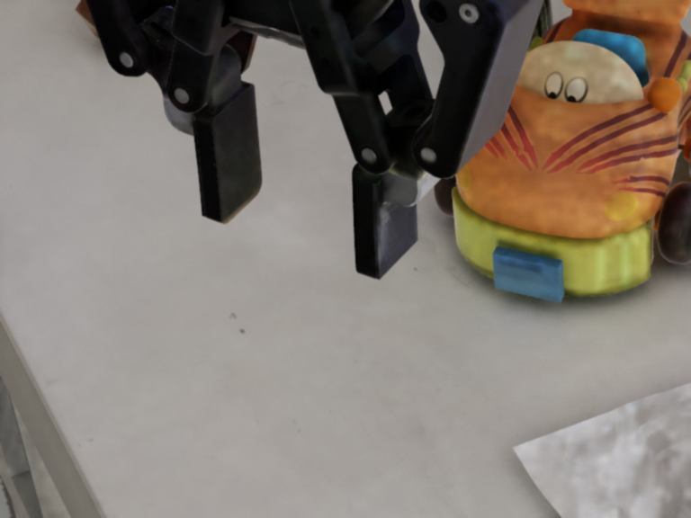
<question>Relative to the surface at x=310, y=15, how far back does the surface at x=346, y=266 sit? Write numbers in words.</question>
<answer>Two hundred twenty-nine millimetres</answer>
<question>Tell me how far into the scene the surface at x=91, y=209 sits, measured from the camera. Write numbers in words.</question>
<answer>Seven hundred eighty-seven millimetres</answer>
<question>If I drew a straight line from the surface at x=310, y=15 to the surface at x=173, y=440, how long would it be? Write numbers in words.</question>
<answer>Two hundred ten millimetres</answer>
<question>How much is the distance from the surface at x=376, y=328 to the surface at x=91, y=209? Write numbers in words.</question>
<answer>One hundred thirty-five millimetres</answer>
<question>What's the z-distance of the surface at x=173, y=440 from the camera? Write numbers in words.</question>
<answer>Six hundred eighty-three millimetres</answer>
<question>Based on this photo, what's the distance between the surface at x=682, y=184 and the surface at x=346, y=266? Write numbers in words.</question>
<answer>One hundred twenty-three millimetres</answer>
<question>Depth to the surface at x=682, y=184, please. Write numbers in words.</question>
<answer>Seven hundred twenty-one millimetres</answer>
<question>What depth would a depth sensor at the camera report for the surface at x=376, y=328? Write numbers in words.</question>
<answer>Seven hundred eighteen millimetres</answer>
